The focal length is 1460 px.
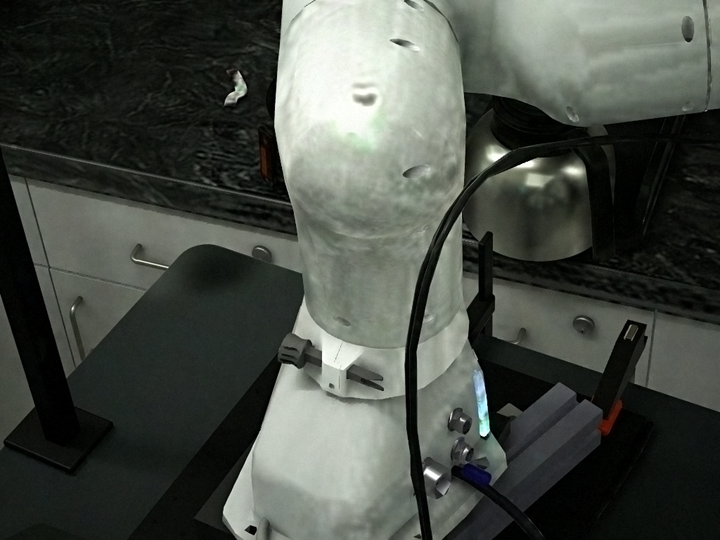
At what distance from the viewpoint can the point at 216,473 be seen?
116.5 cm

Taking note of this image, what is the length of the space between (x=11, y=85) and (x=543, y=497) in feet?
3.463

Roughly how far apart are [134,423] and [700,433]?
0.467 m

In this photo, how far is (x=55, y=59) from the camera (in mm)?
1935

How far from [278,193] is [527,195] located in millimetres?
330

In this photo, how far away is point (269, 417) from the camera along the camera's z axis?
1029 millimetres

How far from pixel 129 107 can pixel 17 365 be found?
0.492 m

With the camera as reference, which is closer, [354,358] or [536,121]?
[354,358]

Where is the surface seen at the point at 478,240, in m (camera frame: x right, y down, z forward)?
(0.130, -0.032, 1.603)

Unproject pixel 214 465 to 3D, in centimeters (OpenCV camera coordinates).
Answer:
(-11.7, 15.6, 117.1)

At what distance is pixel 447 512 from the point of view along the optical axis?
40.95 inches

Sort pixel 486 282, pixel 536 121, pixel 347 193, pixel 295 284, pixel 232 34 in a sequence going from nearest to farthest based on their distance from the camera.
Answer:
pixel 347 193
pixel 486 282
pixel 295 284
pixel 536 121
pixel 232 34

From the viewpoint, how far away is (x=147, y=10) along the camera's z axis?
200.9 cm

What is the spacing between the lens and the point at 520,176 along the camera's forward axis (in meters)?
1.519

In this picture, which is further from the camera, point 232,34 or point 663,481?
point 232,34

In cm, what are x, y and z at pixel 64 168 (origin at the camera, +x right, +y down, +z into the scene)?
(-36.1, -12.4, 179.1)

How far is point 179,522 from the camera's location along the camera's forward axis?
113.2cm

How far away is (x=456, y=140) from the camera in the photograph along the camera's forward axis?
0.809 m

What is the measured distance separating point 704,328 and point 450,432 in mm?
655

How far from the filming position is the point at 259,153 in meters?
1.684

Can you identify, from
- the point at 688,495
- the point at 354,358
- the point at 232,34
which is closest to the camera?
the point at 354,358

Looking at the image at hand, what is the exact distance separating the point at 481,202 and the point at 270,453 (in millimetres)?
611

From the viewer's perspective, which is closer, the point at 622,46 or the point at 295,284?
the point at 622,46
